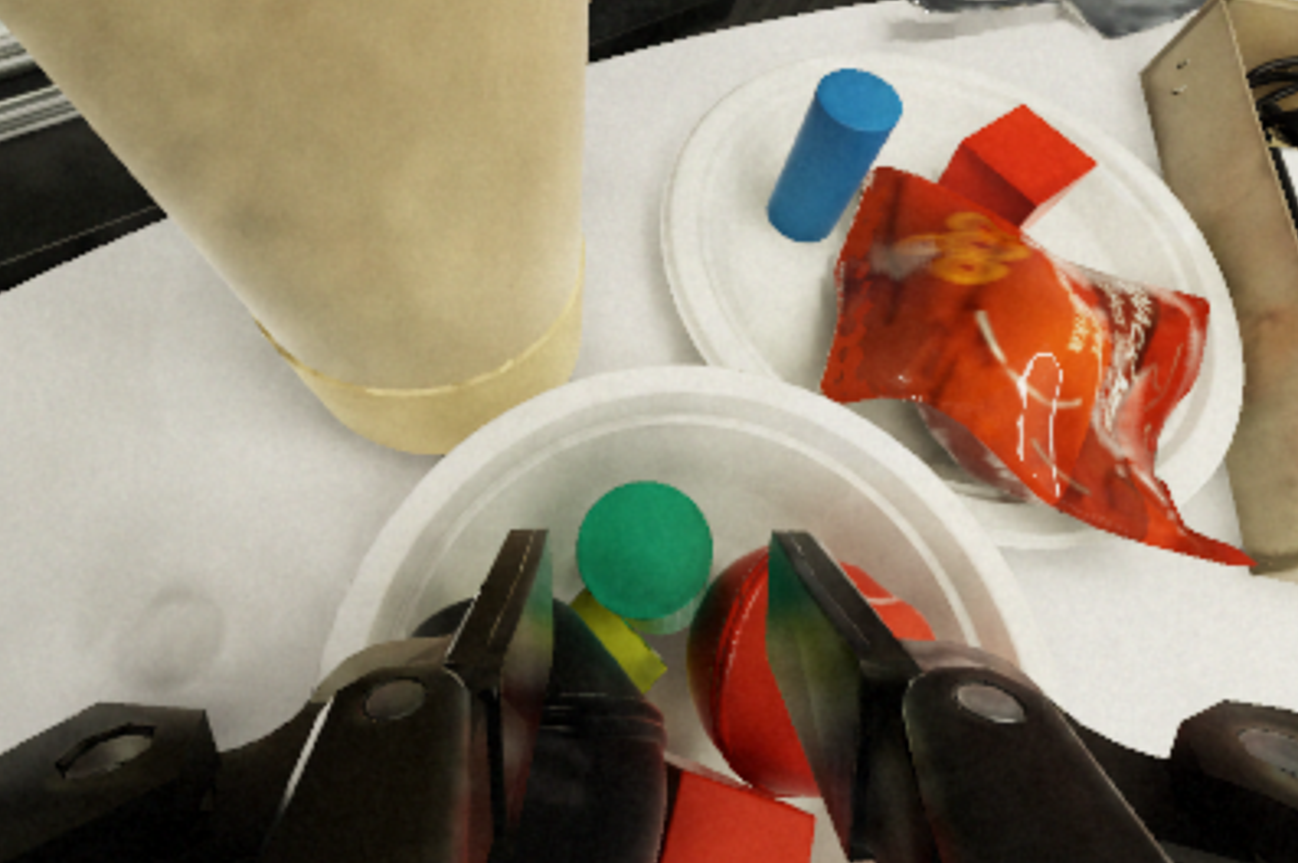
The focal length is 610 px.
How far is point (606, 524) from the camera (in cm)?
13.6
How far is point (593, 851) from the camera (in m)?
0.091
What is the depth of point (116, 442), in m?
0.193
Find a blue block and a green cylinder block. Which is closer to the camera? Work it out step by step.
Blue block: at (858, 96), depth: about 20.4 cm
Green cylinder block: at (642, 521), depth: about 13.5 cm
Compare the depths: 13.5 < 20.4
Closer: green cylinder block
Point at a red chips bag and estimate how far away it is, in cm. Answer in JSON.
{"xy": [923, 272], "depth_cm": 20.4}
